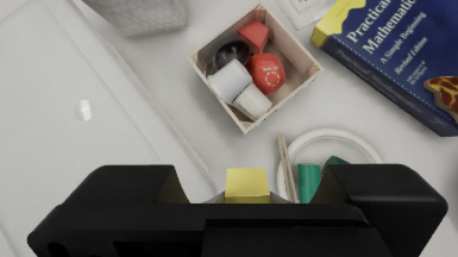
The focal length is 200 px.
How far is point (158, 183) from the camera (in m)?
0.043
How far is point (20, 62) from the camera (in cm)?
21.8
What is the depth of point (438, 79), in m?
0.254
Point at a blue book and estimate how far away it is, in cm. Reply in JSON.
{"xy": [378, 17], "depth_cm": 28.1}
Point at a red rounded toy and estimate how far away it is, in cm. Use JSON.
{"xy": [268, 82], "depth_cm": 27.4}
